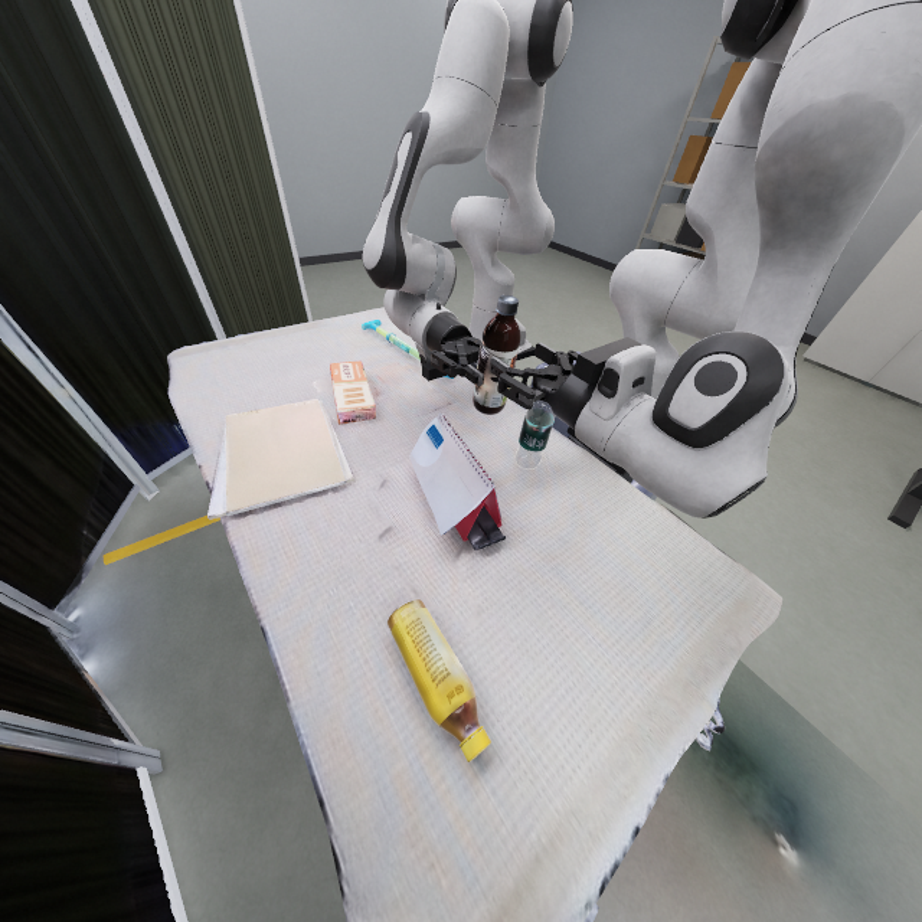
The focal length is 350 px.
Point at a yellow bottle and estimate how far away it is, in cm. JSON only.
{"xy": [445, 689], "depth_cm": 41.7}
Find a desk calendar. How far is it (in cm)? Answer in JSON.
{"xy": [454, 466], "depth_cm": 61.7}
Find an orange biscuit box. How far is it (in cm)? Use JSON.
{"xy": [360, 402], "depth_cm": 84.4}
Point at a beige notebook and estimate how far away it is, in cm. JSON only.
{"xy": [255, 458], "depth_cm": 71.5}
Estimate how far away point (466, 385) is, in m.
0.99
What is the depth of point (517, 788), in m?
0.41
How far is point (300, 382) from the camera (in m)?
0.94
